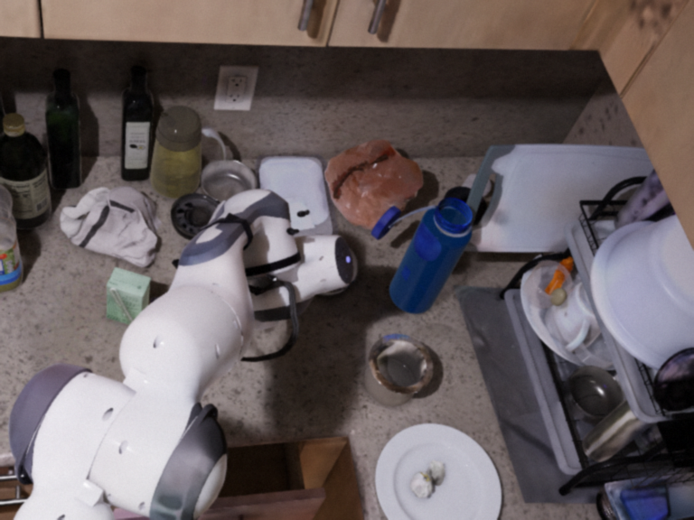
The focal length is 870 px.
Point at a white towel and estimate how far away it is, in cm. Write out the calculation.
Position in the image: (123, 226)
Edges: (70, 204), (155, 232)
Size in pixels = √((155 - 70)² + (232 - 204)²) = 89 px
Real size ≈ 15.8 cm
Depth = focal length × real size / size in pixels = 870 × 15.8 / 89 = 154.4 cm
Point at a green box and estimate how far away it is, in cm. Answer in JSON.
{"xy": [120, 308], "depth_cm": 147.4}
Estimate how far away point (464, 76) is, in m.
1.701
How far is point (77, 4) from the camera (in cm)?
102.8
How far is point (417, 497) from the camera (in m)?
1.454
